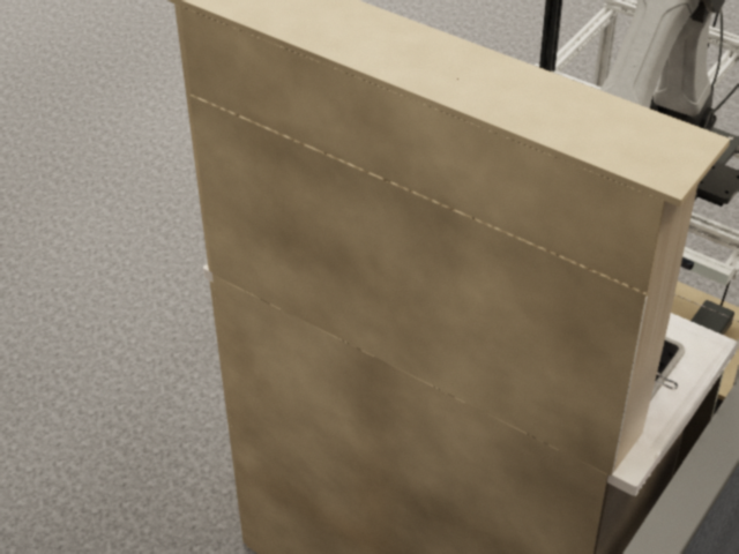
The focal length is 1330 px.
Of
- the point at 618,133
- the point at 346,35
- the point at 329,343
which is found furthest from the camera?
the point at 329,343

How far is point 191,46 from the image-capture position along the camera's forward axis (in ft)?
5.092

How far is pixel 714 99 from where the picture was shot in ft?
10.335

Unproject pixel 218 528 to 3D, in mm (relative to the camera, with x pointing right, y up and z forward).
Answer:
(-258, -431, 2285)

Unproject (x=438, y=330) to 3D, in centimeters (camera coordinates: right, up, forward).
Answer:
(8.2, -6.4, 159.0)

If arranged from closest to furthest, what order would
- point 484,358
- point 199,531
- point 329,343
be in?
point 484,358 → point 329,343 → point 199,531

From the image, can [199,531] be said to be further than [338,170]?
Yes

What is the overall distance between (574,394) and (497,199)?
26.0 cm

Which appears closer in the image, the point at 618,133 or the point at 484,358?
the point at 618,133

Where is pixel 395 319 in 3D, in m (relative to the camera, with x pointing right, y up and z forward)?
(0.032, -0.051, 1.627)

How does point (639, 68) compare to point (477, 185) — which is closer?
point (477, 185)

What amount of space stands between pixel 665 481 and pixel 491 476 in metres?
0.330

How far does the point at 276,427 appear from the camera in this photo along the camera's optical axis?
1957 millimetres

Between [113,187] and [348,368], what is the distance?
4.395 feet

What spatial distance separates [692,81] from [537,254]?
47.8 cm

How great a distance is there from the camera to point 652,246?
131.1 cm

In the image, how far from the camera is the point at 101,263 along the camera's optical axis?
9.064 feet

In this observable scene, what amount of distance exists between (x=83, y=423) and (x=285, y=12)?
47.15 inches

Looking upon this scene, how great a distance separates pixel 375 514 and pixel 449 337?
452mm

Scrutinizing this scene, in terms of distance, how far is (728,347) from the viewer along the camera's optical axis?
1.706 m

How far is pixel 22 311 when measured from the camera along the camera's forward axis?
2665mm

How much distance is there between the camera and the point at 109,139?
306.3 cm

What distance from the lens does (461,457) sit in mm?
1720
